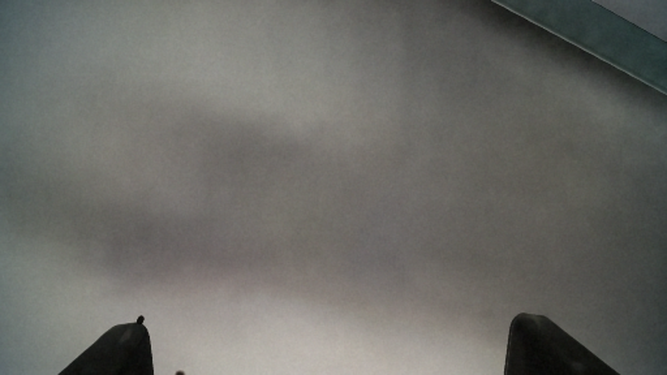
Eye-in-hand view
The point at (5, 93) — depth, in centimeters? 16.3 cm
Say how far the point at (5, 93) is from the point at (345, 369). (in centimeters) 10.8 cm
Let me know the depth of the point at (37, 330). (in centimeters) 18.2 cm
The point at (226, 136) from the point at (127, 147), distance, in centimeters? 2.3 cm
